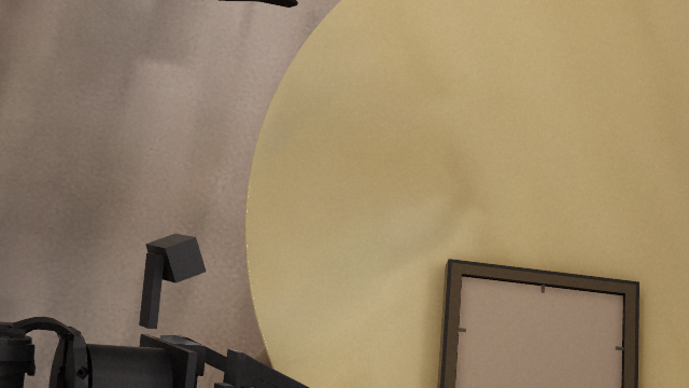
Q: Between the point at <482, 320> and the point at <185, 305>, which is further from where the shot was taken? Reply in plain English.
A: The point at <185, 305> lies farther out.
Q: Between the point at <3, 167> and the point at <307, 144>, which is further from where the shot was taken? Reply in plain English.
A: The point at <3, 167> lies farther out.
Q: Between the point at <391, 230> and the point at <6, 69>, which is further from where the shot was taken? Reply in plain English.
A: The point at <6, 69> lies farther out.
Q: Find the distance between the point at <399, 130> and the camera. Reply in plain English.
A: Approximately 1.3 metres.
